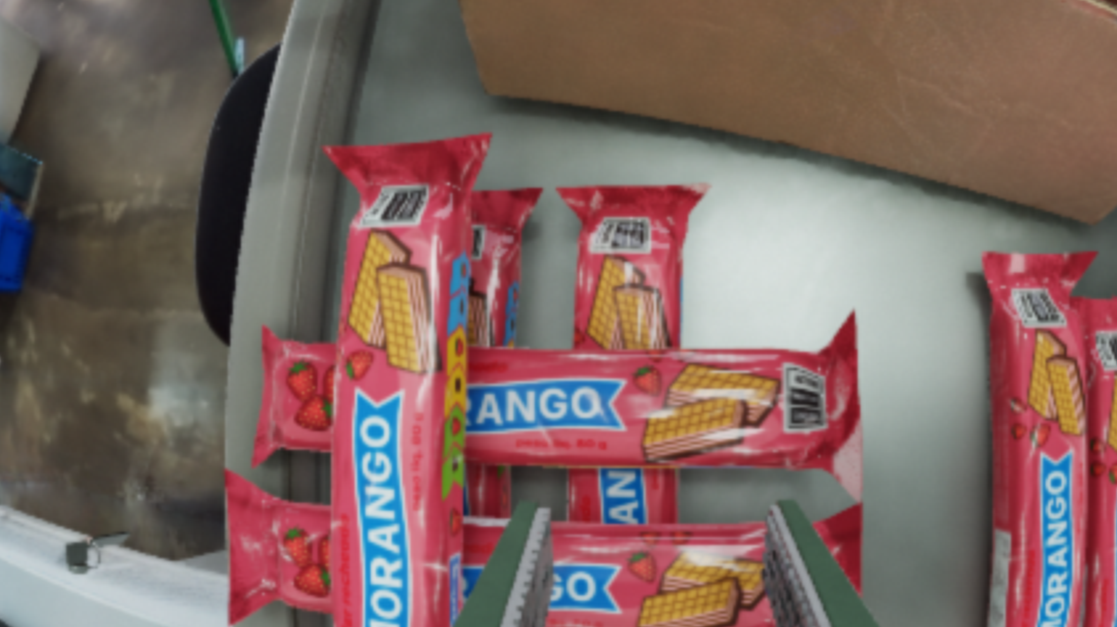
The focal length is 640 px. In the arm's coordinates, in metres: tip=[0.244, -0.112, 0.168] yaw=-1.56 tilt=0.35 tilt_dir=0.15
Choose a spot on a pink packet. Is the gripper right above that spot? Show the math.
Pink packet: pixel (1054, 374)
Going straight down, the gripper lands at: (662, 503)
Offset right in the image ≈ 0.164 m
Offset up in the image ≈ 0.043 m
Image right, in the arm's axes = (cos(yaw), sin(yaw)) = (cos(-1.56), sin(-1.56)) = (0.011, -1.000)
Image up, in the arm's axes = (-sin(yaw), cos(yaw)) = (1.000, 0.011)
Move = offset right × image right + offset up × image up = 0.164 × (0.011, -1.000) + 0.043 × (1.000, 0.011) = (0.045, -0.164) m
Target = tip + move = (0.244, -0.112) + (0.045, -0.164) = (0.289, -0.276) m
Length of the move = √(0.045² + (-0.164)²) = 0.170 m
Lined up (within 0.02 m)? 0.170 ≥ 0.02, so no
